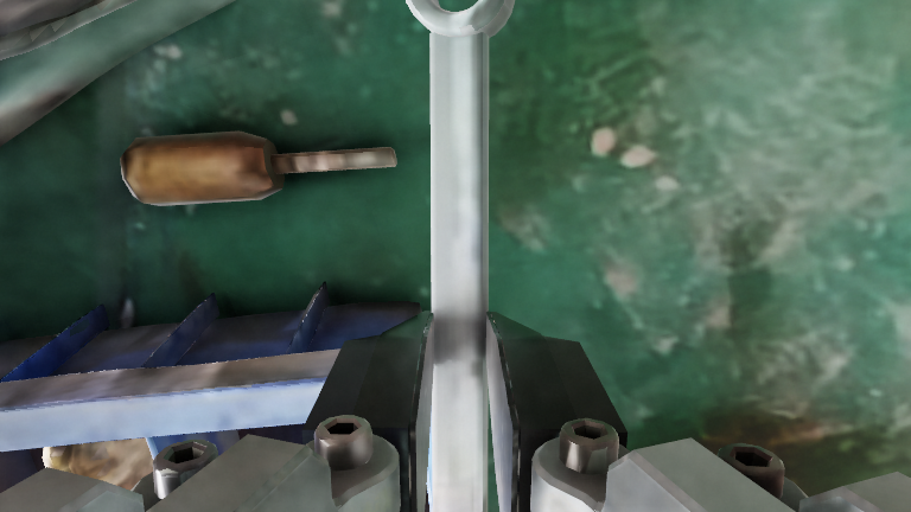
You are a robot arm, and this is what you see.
the amber screwdriver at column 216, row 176 lateral displacement relative to the gripper: 9.6 cm left
the amber screwdriver distance to camera: 24.5 cm
the amber screwdriver up/down offset (gripper frame): 1.7 cm up
